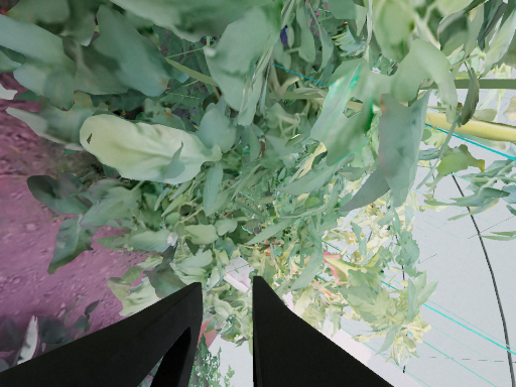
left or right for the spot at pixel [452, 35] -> right
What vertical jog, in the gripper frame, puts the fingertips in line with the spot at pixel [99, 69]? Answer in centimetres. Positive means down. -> -16.2
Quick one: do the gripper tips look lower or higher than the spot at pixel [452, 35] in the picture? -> Lower.
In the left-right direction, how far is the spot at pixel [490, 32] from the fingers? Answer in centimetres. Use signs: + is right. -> +23.4
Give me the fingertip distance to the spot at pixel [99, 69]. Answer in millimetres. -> 388
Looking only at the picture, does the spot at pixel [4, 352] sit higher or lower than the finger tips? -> Lower.
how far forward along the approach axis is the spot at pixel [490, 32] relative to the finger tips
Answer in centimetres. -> 16.8
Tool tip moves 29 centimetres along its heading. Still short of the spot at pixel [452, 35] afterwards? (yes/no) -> No.
